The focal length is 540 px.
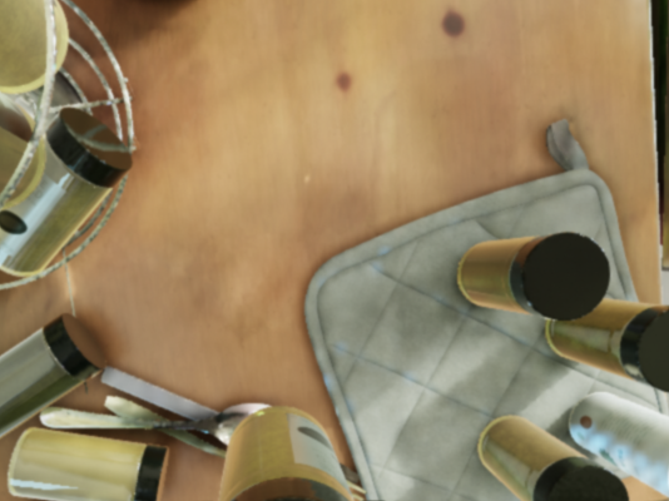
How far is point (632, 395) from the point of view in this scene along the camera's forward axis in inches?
15.29

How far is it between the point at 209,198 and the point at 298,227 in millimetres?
61

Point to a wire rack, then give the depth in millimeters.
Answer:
[67,88], 334 millimeters

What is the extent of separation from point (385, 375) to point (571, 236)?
0.145 metres

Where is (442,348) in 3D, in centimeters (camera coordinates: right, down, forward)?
(7.0, 6.8, 36.9)

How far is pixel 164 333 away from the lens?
1.142 feet

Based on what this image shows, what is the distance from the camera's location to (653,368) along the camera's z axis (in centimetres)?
28.9

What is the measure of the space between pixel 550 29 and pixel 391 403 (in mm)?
261

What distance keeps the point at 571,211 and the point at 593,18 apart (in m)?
0.122

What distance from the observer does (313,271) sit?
14.27 inches

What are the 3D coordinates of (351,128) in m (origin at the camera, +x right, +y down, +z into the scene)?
(0.008, -0.076, 0.367)

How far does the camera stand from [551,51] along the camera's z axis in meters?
0.385

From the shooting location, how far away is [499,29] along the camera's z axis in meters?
0.380

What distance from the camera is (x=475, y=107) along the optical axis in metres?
0.378

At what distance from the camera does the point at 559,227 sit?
37.8 cm
